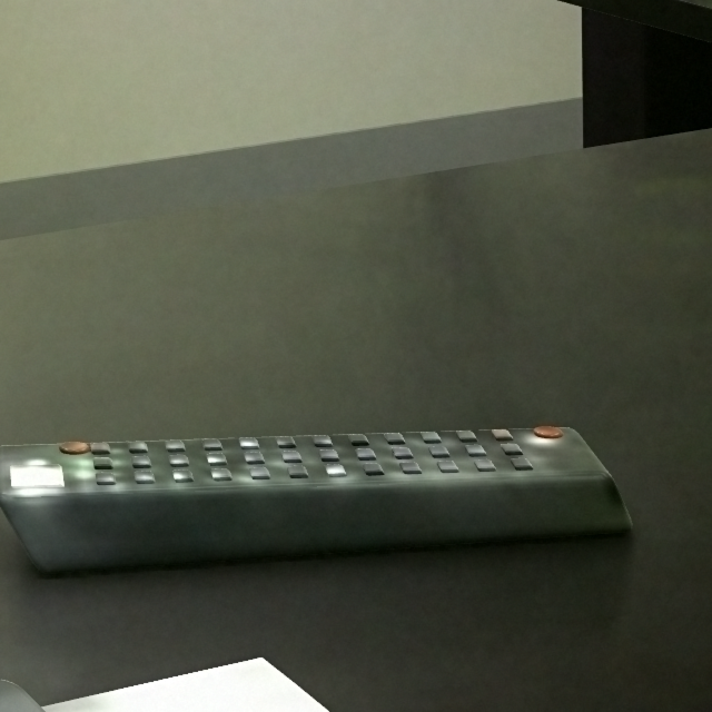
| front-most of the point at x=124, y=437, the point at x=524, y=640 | point at x=524, y=640 |
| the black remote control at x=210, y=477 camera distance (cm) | 65.4 |
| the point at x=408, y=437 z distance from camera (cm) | 69.0 |
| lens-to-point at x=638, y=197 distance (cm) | 101.9 |
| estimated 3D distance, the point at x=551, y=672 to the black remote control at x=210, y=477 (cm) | 11.4 |
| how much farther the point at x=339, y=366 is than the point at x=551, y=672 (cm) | 22.0 |
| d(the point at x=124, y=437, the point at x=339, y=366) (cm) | 9.3 |
